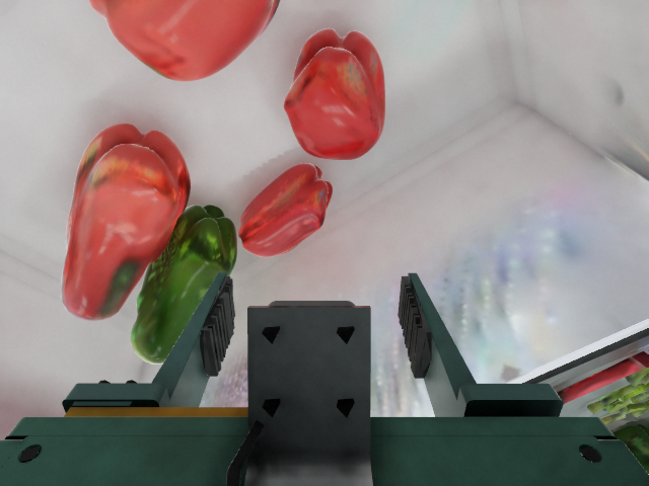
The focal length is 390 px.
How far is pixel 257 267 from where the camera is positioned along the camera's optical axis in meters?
0.42

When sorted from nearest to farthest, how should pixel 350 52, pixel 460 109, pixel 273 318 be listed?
pixel 273 318
pixel 350 52
pixel 460 109

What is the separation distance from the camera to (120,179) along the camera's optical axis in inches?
10.22

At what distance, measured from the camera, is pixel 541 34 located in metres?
0.28

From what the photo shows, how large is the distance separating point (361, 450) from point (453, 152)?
0.34 metres

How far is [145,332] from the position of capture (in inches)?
12.99

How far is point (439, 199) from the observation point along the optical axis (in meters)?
0.35

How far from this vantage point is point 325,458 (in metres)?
0.09

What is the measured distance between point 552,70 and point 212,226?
299 mm

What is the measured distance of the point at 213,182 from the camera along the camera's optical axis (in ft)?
1.17

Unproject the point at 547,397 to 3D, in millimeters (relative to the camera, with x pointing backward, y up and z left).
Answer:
(-109, -43, -62)

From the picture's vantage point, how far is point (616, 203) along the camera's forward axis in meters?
0.27

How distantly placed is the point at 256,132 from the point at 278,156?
0.03 meters

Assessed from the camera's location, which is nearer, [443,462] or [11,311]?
[443,462]

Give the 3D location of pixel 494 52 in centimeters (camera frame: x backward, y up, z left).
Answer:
(-33.1, 16.2, -14.4)

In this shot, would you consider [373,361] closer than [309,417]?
No

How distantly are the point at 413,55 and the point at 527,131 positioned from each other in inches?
4.93

